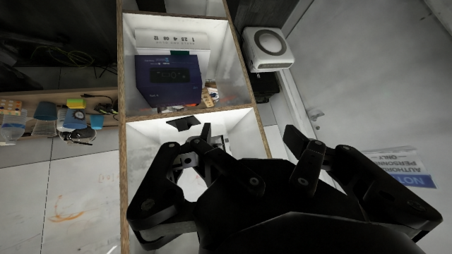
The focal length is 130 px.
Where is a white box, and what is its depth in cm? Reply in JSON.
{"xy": [176, 42], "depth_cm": 40.1}
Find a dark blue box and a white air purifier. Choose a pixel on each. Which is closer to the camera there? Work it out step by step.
Dark blue box: at (166, 81), depth ≈ 38.1 cm
White air purifier: at (262, 57), depth ≈ 117.1 cm
Compare the depths: 38.1 < 117.1
Closer to the camera: dark blue box
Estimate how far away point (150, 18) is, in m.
0.37
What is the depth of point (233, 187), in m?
0.07
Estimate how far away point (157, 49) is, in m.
0.38
